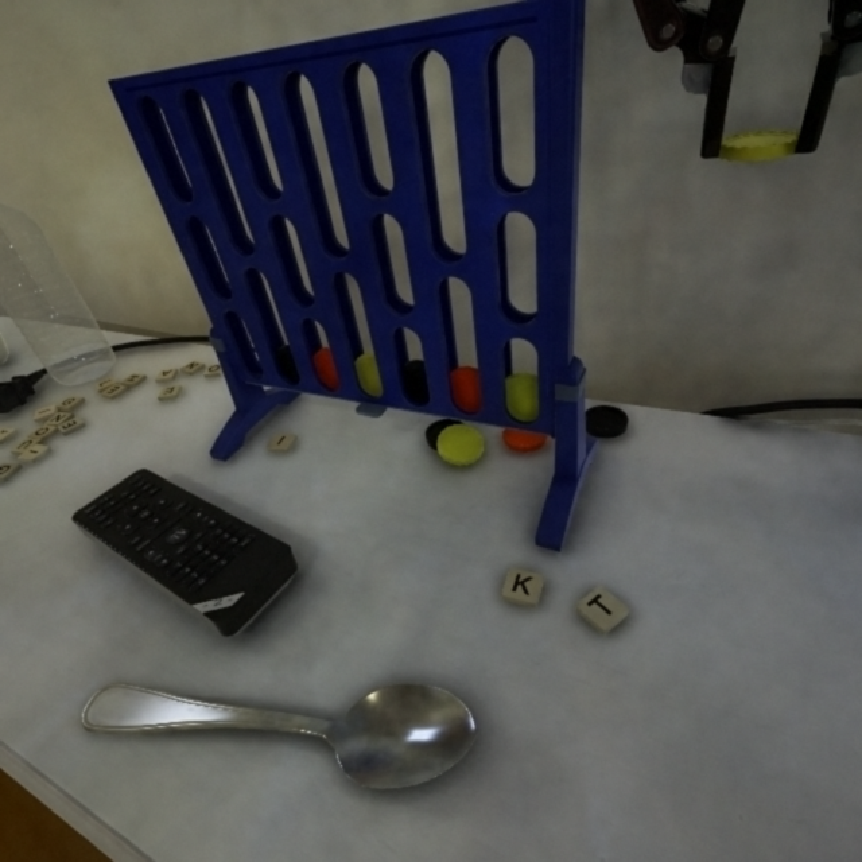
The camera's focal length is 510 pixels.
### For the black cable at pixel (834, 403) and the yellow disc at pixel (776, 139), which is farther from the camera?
the black cable

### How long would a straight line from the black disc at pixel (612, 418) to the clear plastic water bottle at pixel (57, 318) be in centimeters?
approximately 52.3 cm

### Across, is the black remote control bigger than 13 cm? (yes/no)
no

